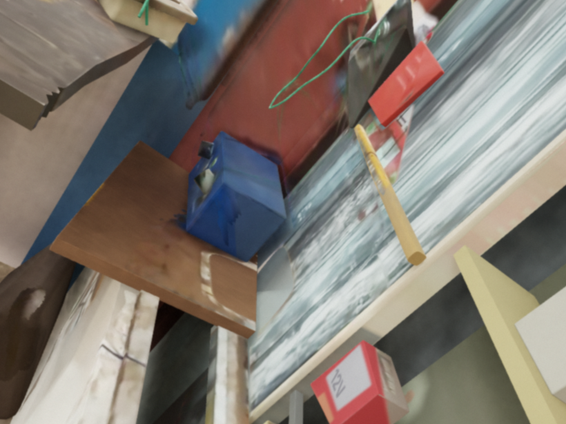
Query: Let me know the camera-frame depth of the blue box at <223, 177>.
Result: About 71.9 cm.
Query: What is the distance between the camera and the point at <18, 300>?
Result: Depth: 76.2 cm.
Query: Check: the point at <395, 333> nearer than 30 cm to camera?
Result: nope
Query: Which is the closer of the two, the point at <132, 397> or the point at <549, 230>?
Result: The point at <132, 397>.
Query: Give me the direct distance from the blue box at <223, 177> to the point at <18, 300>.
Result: 38.8 cm
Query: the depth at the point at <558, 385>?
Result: I'd say 32.5 cm.
